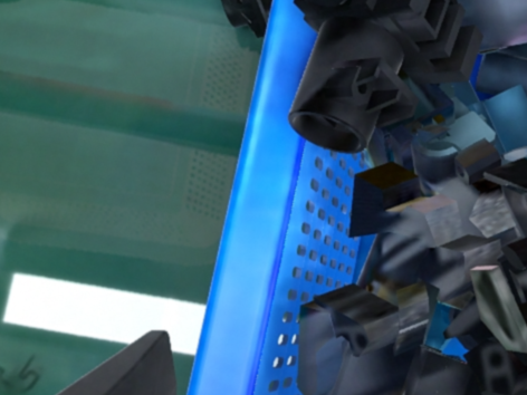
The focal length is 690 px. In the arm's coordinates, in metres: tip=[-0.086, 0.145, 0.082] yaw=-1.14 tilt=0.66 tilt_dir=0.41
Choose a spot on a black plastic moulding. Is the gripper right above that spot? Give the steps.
Black plastic moulding: pixel (339, 106)
Spot straight below the gripper: (351, 337)
Gap right in the image ~ -0.005 m
Gap up in the image ~ 0.066 m
Image right, in the arm's axes = (cos(yaw), sin(yaw)) = (cos(-1.14), sin(-1.14)) = (0.418, -0.909)
Image up, in the arm's axes = (-sin(yaw), cos(yaw)) = (0.909, 0.418)
Move = gap right * image right + gap up * image up = -0.005 * (0.418, -0.909) + 0.066 * (0.909, 0.418) = (0.058, 0.032) m
Goal = tip + move = (-0.086, 0.145) + (0.058, 0.032) = (-0.028, 0.177) m
Length of the move = sqrt(0.058**2 + 0.032**2) = 0.066 m
Lined up (within 0.02 m)? 0.066 >= 0.02, so no
